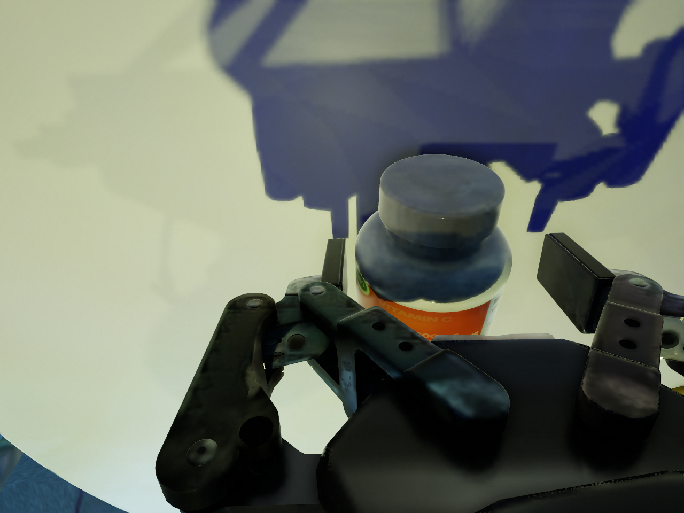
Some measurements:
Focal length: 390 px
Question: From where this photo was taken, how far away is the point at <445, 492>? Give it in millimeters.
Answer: approx. 63 millimeters

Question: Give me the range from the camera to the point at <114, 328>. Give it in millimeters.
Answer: approx. 222 millimeters

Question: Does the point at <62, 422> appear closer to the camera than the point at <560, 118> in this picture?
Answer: no

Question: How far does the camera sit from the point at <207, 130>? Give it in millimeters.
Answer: approx. 146 millimeters

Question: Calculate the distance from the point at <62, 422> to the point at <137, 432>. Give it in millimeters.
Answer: approx. 54 millimeters

